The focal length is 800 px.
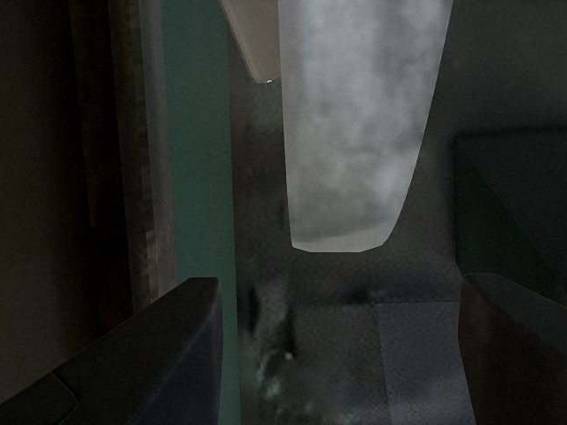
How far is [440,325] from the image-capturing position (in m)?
0.895

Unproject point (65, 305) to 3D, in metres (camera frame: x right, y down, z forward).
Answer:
(-0.080, 0.034, 0.297)

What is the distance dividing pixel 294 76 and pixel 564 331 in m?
0.039

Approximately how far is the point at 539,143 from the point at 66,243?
0.577 metres

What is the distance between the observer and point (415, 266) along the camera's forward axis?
0.875 meters

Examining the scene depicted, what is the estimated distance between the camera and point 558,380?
7.6 cm

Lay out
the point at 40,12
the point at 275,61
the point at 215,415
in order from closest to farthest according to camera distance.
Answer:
the point at 215,415 → the point at 275,61 → the point at 40,12

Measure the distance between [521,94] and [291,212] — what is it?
2.497 feet

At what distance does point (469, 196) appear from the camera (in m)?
0.754

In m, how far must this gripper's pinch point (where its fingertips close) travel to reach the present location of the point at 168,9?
0.458

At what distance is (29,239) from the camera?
25.9 cm

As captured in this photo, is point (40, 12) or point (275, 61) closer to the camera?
point (275, 61)

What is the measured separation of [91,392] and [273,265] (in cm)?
81.2

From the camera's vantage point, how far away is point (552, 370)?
0.252 feet

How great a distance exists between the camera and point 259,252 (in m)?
0.875

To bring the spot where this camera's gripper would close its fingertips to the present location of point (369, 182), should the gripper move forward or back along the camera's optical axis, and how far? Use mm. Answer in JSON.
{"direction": "back", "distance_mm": 22}

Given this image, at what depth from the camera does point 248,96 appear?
2.686 ft

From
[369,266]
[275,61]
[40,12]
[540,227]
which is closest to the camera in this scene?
[275,61]

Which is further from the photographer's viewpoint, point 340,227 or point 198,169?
point 198,169

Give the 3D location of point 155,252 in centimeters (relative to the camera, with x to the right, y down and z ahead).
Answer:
(-4.4, 1.4, 27.9)

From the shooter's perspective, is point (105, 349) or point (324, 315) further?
point (324, 315)

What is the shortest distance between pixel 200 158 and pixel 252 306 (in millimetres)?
287

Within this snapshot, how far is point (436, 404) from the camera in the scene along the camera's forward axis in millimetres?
928

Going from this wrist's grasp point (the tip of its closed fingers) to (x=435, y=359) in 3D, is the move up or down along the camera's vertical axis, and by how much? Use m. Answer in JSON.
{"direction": "down", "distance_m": 0.153}

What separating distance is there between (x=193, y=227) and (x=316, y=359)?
0.345 metres

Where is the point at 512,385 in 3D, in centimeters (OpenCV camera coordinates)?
(2.5, 1.9, 8.7)

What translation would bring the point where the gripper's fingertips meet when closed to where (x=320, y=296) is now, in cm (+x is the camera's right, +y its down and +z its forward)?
(3.3, 7.9, 78.1)
